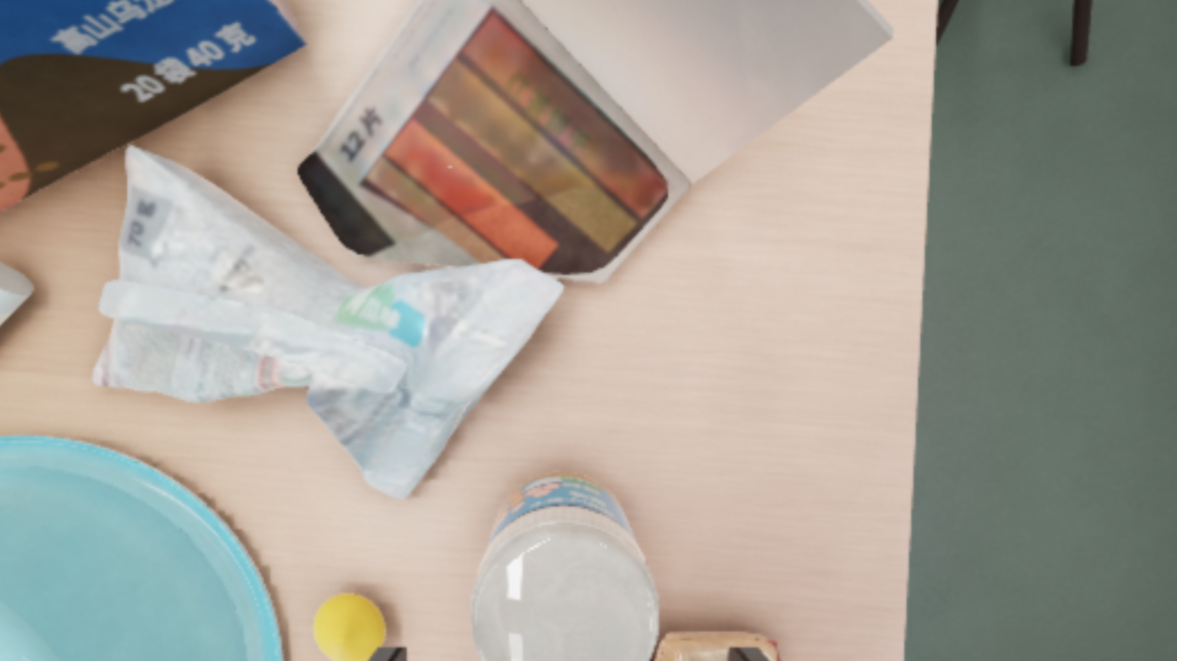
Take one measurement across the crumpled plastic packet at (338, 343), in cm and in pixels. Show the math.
Actual span ≈ 16.5 cm
Edges: (118, 279), (488, 387)
Span in the image = √((488 - 118)² + (387 - 279)²) = 385 px
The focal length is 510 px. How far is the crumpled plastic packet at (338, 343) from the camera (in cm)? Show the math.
Depth = focal length · actual span / span in the image = 510 · 16.5 / 385 = 21.9 cm
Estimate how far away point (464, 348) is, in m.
0.22
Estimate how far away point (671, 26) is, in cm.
16.8
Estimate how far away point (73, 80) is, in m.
0.20
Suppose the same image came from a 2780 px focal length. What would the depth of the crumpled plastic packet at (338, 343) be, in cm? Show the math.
Depth = focal length · actual span / span in the image = 2780 · 16.5 / 385 = 119.1 cm
